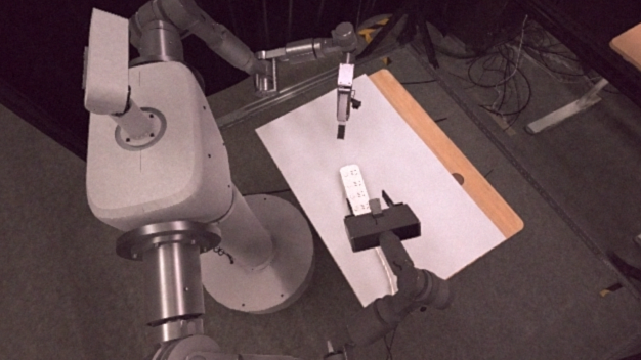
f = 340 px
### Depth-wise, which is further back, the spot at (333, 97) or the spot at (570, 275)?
spot at (570, 275)

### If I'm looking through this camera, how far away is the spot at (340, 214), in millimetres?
1134

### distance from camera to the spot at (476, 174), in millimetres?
1194

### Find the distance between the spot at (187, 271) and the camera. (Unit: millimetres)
567

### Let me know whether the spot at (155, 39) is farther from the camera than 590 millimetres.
Yes.

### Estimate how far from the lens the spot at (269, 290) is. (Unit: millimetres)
1389

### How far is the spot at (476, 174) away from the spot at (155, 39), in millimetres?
1064

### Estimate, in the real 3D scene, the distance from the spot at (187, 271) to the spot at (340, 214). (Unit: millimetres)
637

